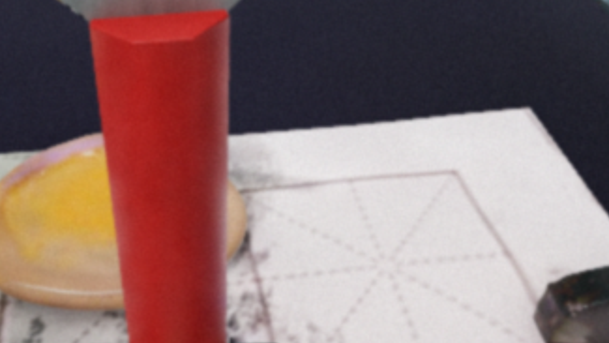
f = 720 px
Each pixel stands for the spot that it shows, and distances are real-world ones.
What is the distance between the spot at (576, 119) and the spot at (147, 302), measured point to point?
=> Roughly 34.3 centimeters.
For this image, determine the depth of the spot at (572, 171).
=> Roughly 34.8 centimeters.
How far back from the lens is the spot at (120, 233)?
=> Roughly 7.5 centimeters.
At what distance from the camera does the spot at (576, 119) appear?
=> Roughly 38.4 centimeters.
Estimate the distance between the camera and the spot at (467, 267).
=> Roughly 30.0 centimeters.
